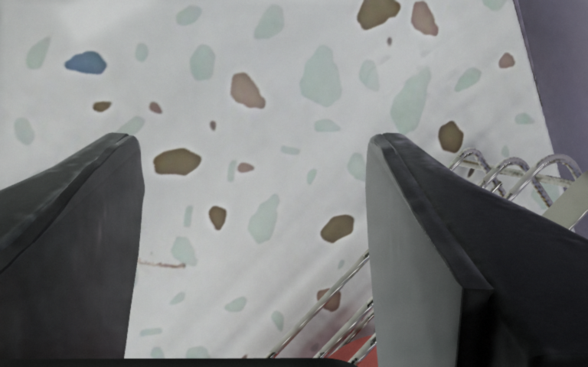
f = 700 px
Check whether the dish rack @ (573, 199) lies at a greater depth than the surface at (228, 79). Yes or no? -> no
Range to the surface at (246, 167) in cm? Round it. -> 31 centimetres
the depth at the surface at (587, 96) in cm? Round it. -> 40 centimetres
